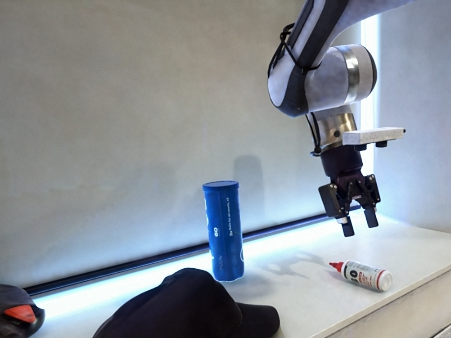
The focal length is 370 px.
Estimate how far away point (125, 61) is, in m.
0.746
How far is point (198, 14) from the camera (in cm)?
82.1
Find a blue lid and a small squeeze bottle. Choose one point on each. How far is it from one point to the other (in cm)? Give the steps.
Blue lid: pixel (230, 184), depth ≈ 78.2 cm
Small squeeze bottle: pixel (367, 276), depth ≈ 73.6 cm
Gap in the image plane ≈ 33.4 cm
Depth gap = 78.2 − 73.6 = 4.6 cm
Straight-line distance = √(gap in the image plane² + depth gap²) = √(33.4² + 4.6²) = 33.7 cm
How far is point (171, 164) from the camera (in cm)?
84.4
